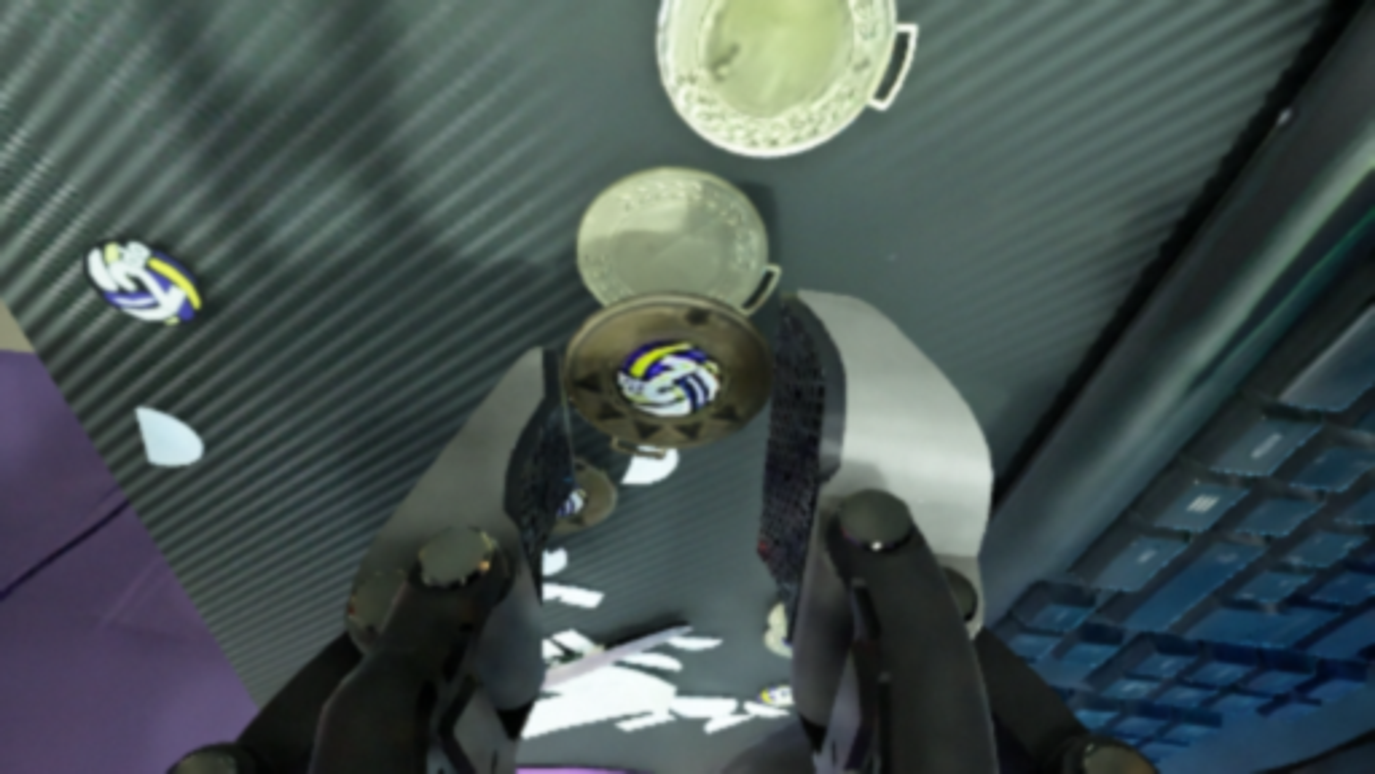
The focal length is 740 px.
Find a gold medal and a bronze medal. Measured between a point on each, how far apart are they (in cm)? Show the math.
Gold medal: at (729, 253), depth ≈ 14.4 cm
Bronze medal: at (691, 361), depth ≈ 12.9 cm
Difference in the image plane ≈ 2.3 cm
Depth difference = 14.4 - 12.9 = 1.5 cm
Distance = sqrt(difference in the image plane^2 + depth difference^2) = sqrt(2.3^2 + 1.5^2) = 2.7 cm
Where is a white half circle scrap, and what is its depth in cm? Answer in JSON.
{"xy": [173, 447], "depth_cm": 18.4}
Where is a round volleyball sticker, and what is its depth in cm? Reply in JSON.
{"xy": [111, 264], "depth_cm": 14.4}
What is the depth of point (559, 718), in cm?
31.0
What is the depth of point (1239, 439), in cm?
16.1
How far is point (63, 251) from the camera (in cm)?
14.5
